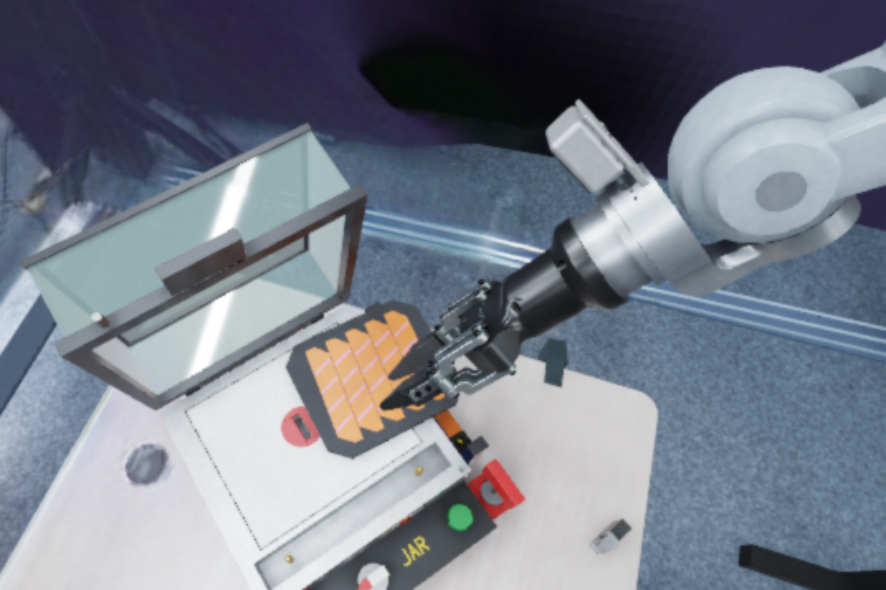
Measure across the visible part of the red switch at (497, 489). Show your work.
True size ≈ 4.3 cm
Edges: (482, 469), (511, 508)
Size in the image = sqrt((511 - 482)^2 + (508 - 469)^2) = 49 px
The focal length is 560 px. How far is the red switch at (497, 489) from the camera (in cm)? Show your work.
Distance from the camera = focal length * true size / size in the image = 560 * 4.3 / 49 = 49.1 cm
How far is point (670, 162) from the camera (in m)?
0.340
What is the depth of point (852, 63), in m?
0.315
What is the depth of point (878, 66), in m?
0.297
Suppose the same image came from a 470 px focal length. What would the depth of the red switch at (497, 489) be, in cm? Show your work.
Distance from the camera = focal length * true size / size in the image = 470 * 4.3 / 49 = 41.2 cm
